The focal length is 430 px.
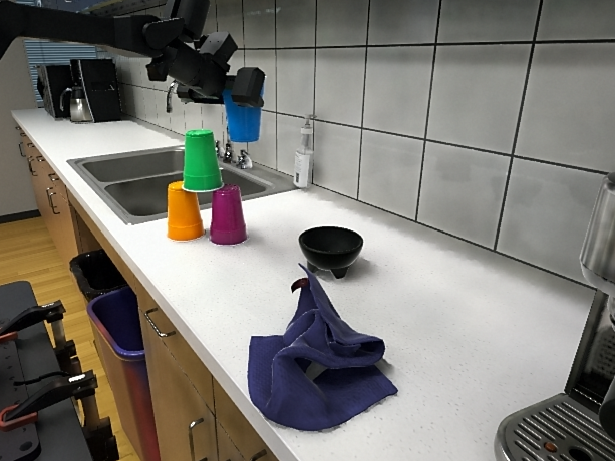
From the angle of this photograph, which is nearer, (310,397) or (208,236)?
(310,397)

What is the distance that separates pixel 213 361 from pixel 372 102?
76.5 cm

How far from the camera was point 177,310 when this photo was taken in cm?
70.1

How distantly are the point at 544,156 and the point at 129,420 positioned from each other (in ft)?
4.383

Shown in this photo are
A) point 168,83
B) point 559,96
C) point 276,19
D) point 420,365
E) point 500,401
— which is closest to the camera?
point 500,401

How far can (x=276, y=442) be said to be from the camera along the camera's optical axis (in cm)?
49.1

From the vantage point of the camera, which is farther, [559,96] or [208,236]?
[208,236]

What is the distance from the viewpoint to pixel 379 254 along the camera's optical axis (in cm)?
91.3

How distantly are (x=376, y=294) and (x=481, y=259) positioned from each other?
27.2cm

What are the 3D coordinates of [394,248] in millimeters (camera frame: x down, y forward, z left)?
(37, 942, -184)

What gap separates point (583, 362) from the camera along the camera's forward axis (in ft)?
1.625

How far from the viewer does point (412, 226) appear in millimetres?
1055

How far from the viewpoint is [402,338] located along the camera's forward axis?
0.652 meters

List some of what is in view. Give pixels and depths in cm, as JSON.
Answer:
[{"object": "dark blue cloth", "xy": [290, 408], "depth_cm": 48.7}, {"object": "green cup", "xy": [209, 171], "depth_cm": 89.0}]

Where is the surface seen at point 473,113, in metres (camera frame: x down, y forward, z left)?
(-0.237, 0.894, -0.333)

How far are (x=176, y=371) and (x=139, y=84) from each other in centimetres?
210.0

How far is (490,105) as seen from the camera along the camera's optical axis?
0.863 metres

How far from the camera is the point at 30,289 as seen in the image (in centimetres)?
76.1
